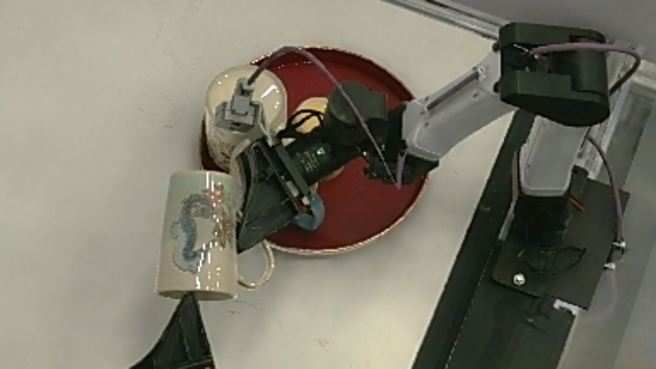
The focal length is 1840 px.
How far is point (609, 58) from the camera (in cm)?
248.3
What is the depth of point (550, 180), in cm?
219.5
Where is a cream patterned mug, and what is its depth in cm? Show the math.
Pixel: (195, 214)
Endpoints: (211, 300), (227, 174)
Apparent size = √((227 - 211)² + (300 - 174)²) = 127 px
Physical size ≈ 15.2 cm
Depth = focal length · physical size / apparent size = 1840 · 15.2 / 127 = 220.2 cm
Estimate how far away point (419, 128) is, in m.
2.12
